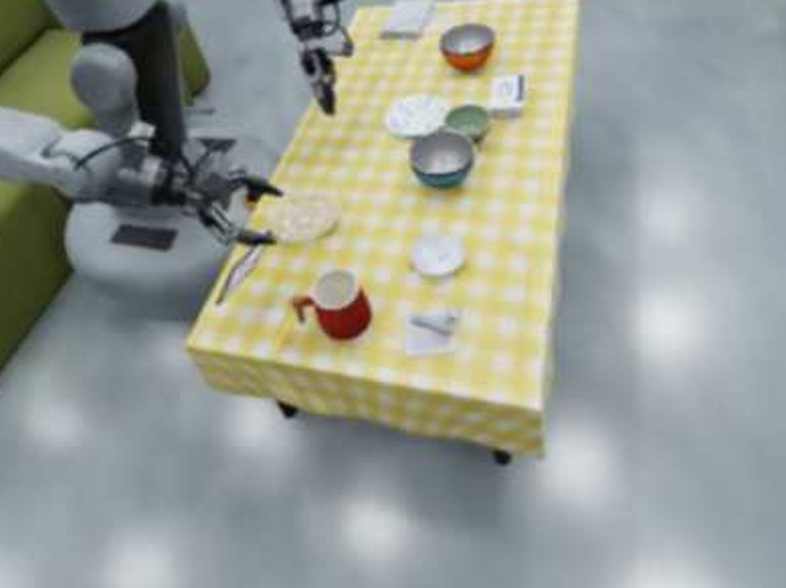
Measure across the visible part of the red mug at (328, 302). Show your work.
Real span ≈ 10.8 cm
Edges: (317, 279), (347, 339)
Span in pixels = √((347 − 317)² + (339 − 279)²) = 67 px
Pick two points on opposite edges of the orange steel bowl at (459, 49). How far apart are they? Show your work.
Real span ≈ 11.5 cm
Edges: (442, 53), (494, 40)
Span in pixels = √((494 − 442)² + (53 − 40)²) = 54 px
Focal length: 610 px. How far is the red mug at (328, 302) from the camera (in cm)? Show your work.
Depth = focal length × real span / span in pixels = 610 × 10.8 / 67 = 98.3 cm
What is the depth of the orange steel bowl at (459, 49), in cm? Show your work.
Depth = focal length × real span / span in pixels = 610 × 11.5 / 54 = 129.9 cm
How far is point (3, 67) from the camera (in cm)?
206.4
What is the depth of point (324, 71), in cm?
123.8
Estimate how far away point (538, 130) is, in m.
1.217
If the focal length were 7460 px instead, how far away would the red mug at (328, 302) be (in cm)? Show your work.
Depth = focal length × real span / span in pixels = 7460 × 10.8 / 67 = 1202.5 cm
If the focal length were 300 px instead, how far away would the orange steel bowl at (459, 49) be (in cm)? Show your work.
Depth = focal length × real span / span in pixels = 300 × 11.5 / 54 = 63.9 cm
